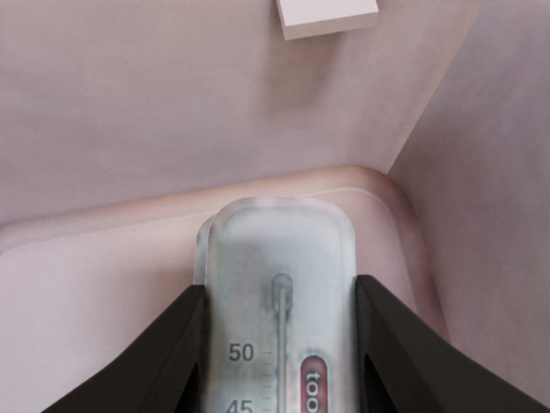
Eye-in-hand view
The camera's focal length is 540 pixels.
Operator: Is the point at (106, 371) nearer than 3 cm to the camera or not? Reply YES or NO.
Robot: NO
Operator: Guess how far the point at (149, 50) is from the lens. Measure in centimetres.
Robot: 10.6 cm
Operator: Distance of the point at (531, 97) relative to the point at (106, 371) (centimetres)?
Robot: 8.8 cm
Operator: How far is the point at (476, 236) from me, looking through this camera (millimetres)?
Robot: 135 mm
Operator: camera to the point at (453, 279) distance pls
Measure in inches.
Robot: 6.1 in
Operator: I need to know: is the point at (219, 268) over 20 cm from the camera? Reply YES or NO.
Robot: NO
